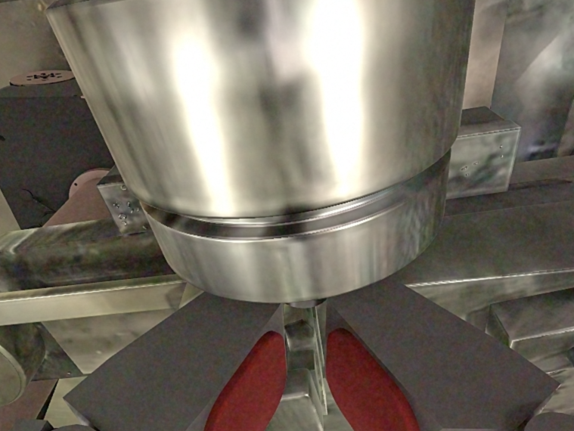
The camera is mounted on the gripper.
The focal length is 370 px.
Say the depth of the spot at (554, 312).
[A] 12.6 cm
[B] 25.4 cm
A
Determine whether the spot at (19, 269) is positioned farther from the camera than the spot at (402, 261).
[A] No
[B] Yes
B
Distance of the spot at (296, 59) from the lens?
[A] 7.1 cm
[B] 4.3 cm
[C] 11.7 cm
B
Need depth of the spot at (572, 282) from the camera.
[A] 13.0 cm
[B] 22.6 cm
A
